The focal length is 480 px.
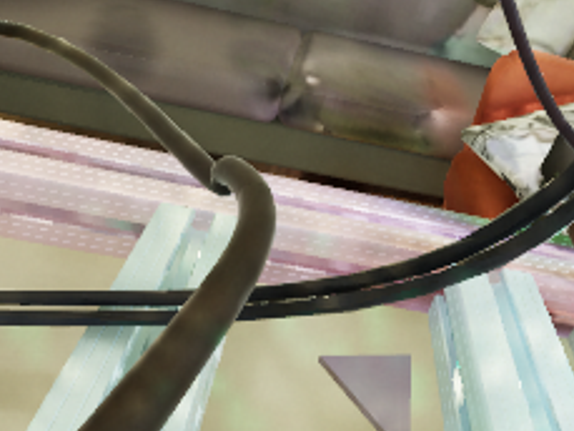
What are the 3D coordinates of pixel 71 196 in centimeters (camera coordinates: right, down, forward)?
(-8.5, -0.8, 21.3)

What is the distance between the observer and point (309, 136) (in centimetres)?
132.8

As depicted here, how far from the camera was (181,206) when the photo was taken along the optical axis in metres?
0.207

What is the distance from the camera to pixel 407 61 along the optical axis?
5.083 feet

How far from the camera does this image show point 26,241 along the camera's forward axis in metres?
0.233

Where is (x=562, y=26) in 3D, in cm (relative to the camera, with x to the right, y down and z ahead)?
(84.5, -57.1, 133.1)

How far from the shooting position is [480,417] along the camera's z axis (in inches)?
5.97

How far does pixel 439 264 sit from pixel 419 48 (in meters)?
1.708

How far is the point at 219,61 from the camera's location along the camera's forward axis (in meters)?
1.298

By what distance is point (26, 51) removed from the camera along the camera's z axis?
129.7cm

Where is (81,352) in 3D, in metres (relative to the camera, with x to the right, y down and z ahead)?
(-0.056, 0.039, 0.148)

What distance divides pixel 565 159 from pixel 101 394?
0.864 feet

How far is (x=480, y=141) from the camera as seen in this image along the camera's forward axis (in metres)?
0.809

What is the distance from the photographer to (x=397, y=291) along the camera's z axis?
0.399ft
